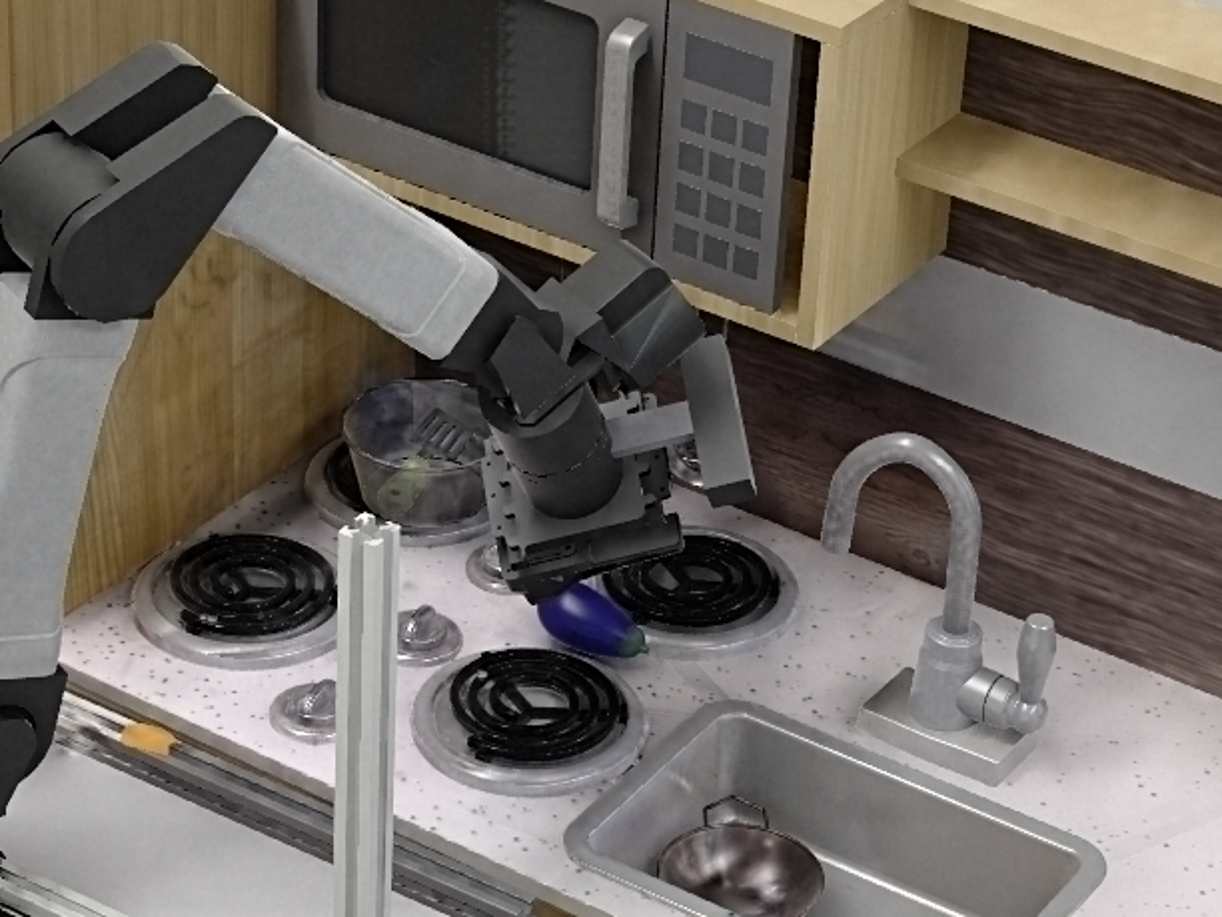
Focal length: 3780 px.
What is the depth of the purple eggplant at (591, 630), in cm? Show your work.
True size ≈ 3.5 cm
Edges: (578, 651), (611, 601)
Size in the image = √((611 - 578)² + (651 - 601)²) = 60 px
Distance from the camera = focal length · true size / size in the image = 3780 · 3.5 / 60 = 220.5 cm
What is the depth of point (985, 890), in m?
2.123
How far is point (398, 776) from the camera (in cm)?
210.5
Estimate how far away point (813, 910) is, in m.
2.133
